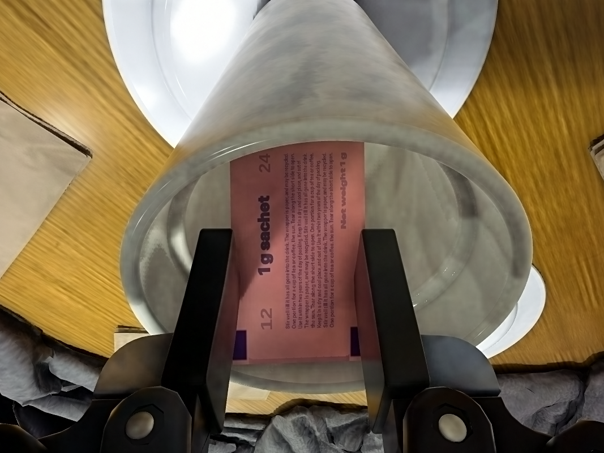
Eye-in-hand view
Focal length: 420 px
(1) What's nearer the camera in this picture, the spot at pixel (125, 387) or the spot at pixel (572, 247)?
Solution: The spot at pixel (125, 387).
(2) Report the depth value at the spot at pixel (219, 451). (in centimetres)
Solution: 48 centimeters.
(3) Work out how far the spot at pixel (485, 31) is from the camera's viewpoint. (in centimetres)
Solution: 20 centimeters.
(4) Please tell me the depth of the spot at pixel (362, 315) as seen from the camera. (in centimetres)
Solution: 9 centimeters.
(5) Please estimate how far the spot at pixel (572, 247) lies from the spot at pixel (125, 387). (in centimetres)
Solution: 33 centimeters.
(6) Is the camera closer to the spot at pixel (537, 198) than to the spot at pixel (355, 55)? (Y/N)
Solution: N.
